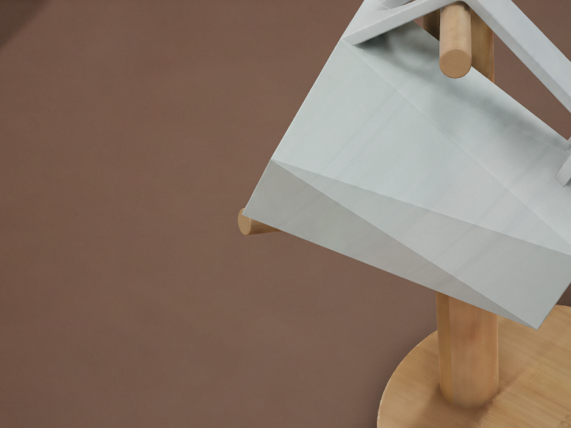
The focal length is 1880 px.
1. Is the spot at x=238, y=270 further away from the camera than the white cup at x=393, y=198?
Yes
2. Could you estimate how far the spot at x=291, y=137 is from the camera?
Roughly 60.4cm
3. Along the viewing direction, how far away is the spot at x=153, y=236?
Roughly 89.3cm
